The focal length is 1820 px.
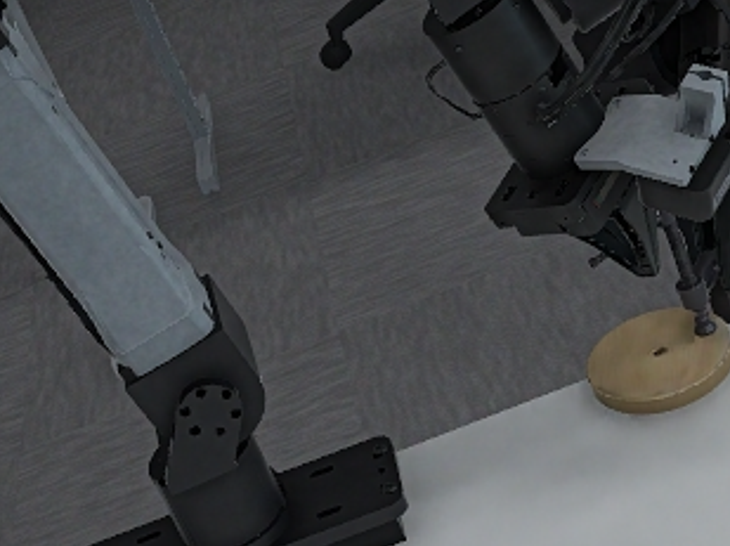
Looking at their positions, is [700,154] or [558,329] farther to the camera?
[558,329]

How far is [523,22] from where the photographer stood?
936mm

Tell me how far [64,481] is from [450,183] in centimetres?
78.1

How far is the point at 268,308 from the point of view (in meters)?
2.790

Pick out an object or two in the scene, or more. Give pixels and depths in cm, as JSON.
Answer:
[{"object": "light wooden disc", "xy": [643, 379], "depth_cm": 107.9}]

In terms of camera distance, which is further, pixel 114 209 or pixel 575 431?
pixel 575 431

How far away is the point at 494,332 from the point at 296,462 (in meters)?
0.332

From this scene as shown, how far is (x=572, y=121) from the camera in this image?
0.962 meters

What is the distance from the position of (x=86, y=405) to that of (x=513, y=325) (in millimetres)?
673

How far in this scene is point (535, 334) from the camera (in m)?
2.481

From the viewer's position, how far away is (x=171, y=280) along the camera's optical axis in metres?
0.964

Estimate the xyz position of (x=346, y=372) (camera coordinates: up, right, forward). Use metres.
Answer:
(-0.140, -0.026, 2.568)

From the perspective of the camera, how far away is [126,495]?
2508 mm

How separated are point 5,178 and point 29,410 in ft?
6.277

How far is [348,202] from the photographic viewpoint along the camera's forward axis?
2.984 m

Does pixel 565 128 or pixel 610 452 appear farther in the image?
pixel 610 452

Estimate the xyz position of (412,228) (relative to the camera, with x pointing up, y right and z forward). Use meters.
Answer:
(0.070, 0.074, 2.840)

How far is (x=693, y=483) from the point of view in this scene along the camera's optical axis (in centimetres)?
100.5
